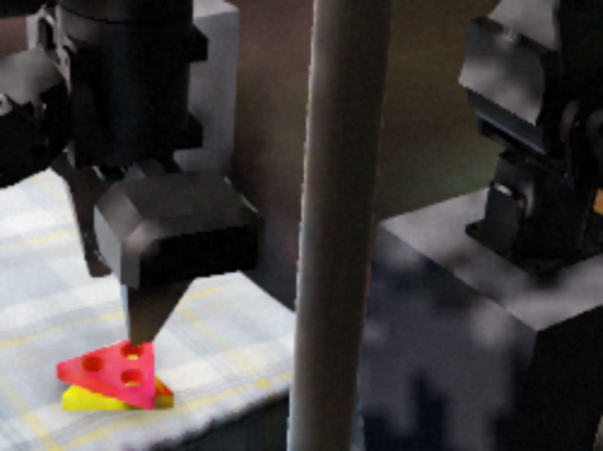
Is the yellow triangle at pixel [85, 401] set back farther from the camera than the point at [551, 153]?
no

Is the point at [225, 32] set back farther from the camera than the red triangle at pixel [124, 355]?
yes

Is the point at [416, 285] set back farther from the camera than the point at [213, 114]?
no

Is the point at [546, 25] set back farther from the camera than the point at [160, 143]?
yes

how far apart the yellow triangle at pixel [85, 401] and the point at [546, 25]
(in centimetres)
31.0 cm

Estimate depth: the point at [206, 416]. (in centimetres)
57.4 cm

